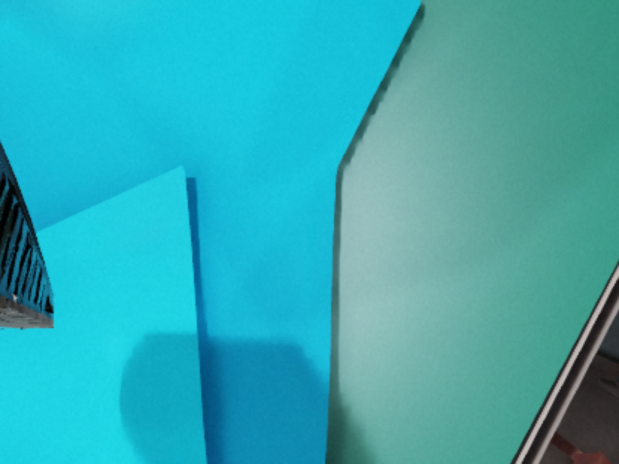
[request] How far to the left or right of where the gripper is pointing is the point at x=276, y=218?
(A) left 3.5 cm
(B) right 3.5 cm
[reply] (B) right 3.5 cm
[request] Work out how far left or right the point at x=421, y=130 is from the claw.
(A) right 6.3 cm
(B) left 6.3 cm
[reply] (A) right 6.3 cm
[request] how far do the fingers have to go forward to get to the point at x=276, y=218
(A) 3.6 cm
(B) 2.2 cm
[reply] (A) 3.6 cm
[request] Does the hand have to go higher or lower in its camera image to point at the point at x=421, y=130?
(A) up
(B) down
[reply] (A) up
